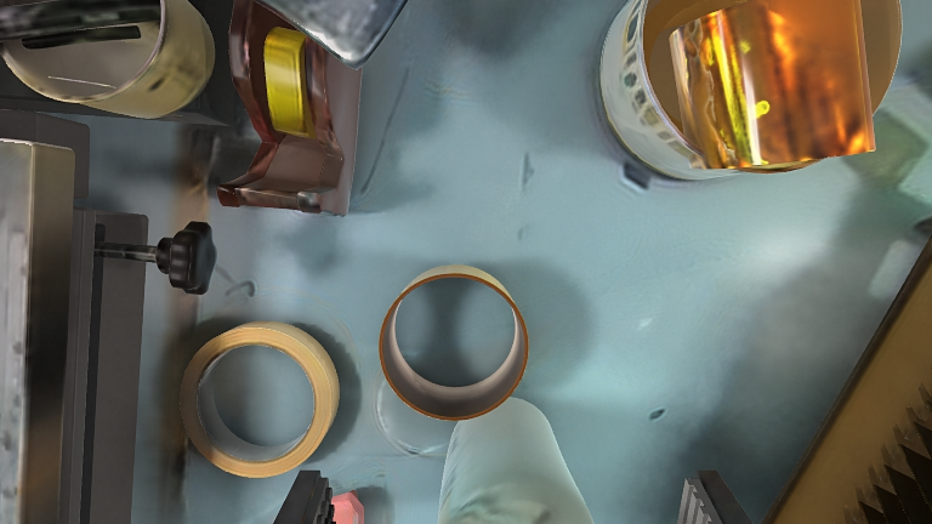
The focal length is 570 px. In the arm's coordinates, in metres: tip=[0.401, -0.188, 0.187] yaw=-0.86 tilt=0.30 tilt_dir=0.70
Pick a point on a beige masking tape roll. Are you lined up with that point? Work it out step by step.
Beige masking tape roll: at (316, 366)
Going straight down, the gripper lands at: (478, 313)
Offset right in the picture ≈ -0.105 m
Offset up in the picture ≈ -0.032 m
Picture right, in the arm's axes = (cos(yaw), sin(yaw)) = (cos(-0.86), sin(-0.86)) = (0.652, -0.758)
Picture up, in the arm's axes = (-sin(yaw), cos(yaw)) = (0.758, 0.652)
Move = offset right · picture right + offset up · picture up = -0.105 · (0.652, -0.758) + (-0.032) · (0.758, 0.652) = (-0.093, 0.059) m
Target = tip + move = (0.401, -0.188) + (-0.093, 0.059) = (0.308, -0.129) m
Distance to move = √((-0.093)² + 0.059²) = 0.110 m
Lined up (within 0.02 m)? 0.110 ≥ 0.02, so no
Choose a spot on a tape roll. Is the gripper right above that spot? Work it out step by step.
Tape roll: at (490, 391)
Going straight down, the gripper lands at: (478, 313)
Offset right in the picture ≈ 0.008 m
Offset up in the picture ≈ -0.045 m
Picture right, in the arm's axes = (cos(yaw), sin(yaw)) = (cos(-0.86), sin(-0.86)) = (0.652, -0.758)
Picture up, in the arm's axes = (-sin(yaw), cos(yaw)) = (0.758, 0.652)
Move = offset right · picture right + offset up · picture up = 0.008 · (0.652, -0.758) + (-0.045) · (0.758, 0.652) = (-0.029, -0.035) m
Target = tip + move = (0.401, -0.188) + (-0.029, -0.035) = (0.372, -0.223) m
Distance to move = √((-0.029)² + (-0.035)²) = 0.045 m
Lined up (within 0.02 m)? 0.045 ≥ 0.02, so no
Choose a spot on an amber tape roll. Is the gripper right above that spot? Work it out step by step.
Amber tape roll: at (771, 95)
Going straight down, the gripper lands at: (478, 313)
Offset right in the picture ≈ 0.130 m
Offset up in the picture ≈ 0.122 m
Picture right, in the arm's axes = (cos(yaw), sin(yaw)) = (cos(-0.86), sin(-0.86)) = (0.652, -0.758)
Picture up, in the arm's axes = (-sin(yaw), cos(yaw)) = (0.758, 0.652)
Move = offset right · picture right + offset up · picture up = 0.130 · (0.652, -0.758) + 0.122 · (0.758, 0.652) = (0.177, -0.019) m
Target = tip + move = (0.401, -0.188) + (0.177, -0.019) = (0.578, -0.207) m
Distance to move = √(0.177² + (-0.019)²) = 0.178 m
Lined up (within 0.02 m)? 0.178 ≥ 0.02, so no
